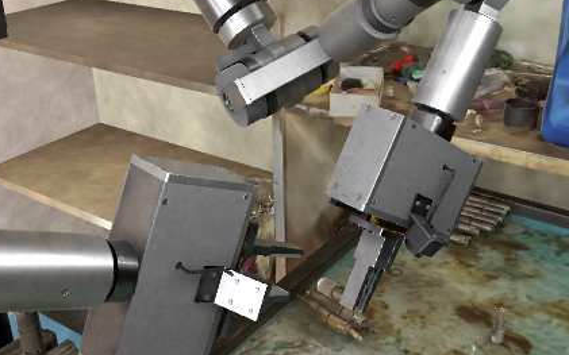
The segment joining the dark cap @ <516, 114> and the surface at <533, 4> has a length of 0.40 m.
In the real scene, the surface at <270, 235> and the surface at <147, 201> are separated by 1.08 m, point to point.
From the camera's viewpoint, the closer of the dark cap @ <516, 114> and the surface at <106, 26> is the dark cap @ <516, 114>.
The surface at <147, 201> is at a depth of 0.45 m.
